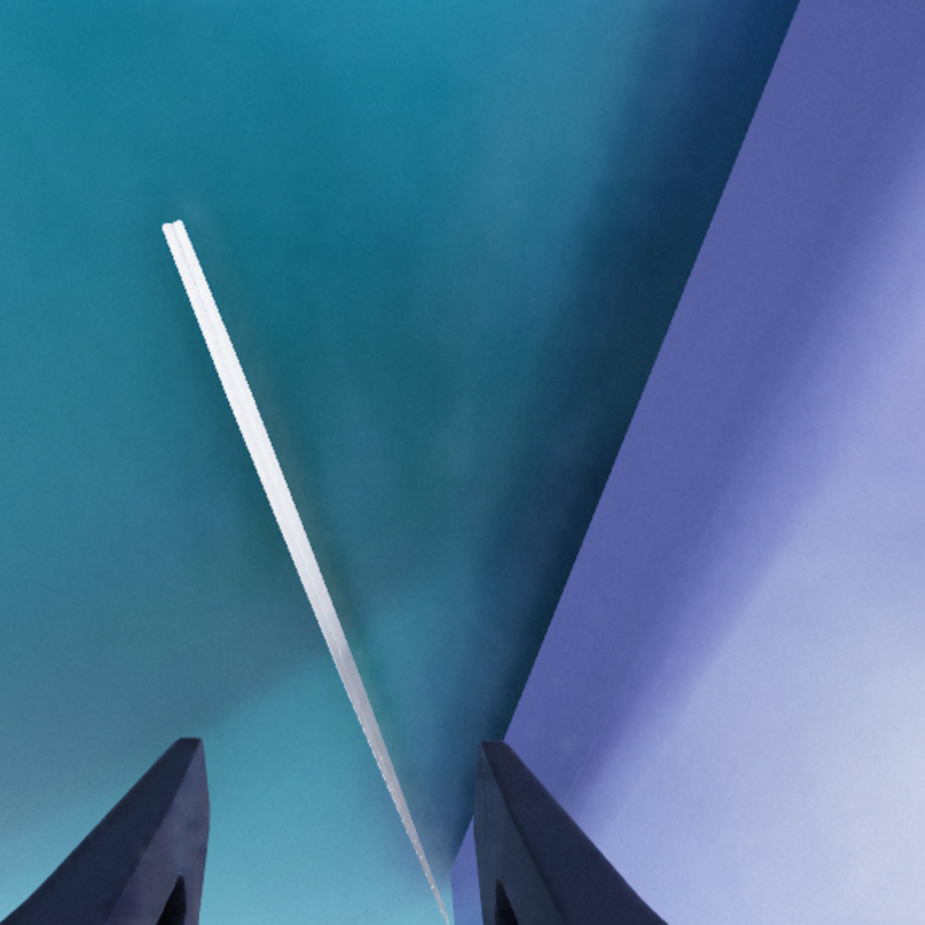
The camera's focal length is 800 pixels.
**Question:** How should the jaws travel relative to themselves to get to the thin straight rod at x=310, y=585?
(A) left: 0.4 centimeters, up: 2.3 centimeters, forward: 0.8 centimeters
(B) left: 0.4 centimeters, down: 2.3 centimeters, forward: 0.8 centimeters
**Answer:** (A)

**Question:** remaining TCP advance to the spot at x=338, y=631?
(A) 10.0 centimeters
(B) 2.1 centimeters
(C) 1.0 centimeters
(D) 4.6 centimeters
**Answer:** (C)

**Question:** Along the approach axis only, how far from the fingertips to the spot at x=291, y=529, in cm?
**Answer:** 0.5 centimeters

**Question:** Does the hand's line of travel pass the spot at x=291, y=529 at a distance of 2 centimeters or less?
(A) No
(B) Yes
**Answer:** (A)

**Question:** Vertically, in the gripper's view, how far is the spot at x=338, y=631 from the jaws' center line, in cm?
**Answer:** up: 1.5 centimeters

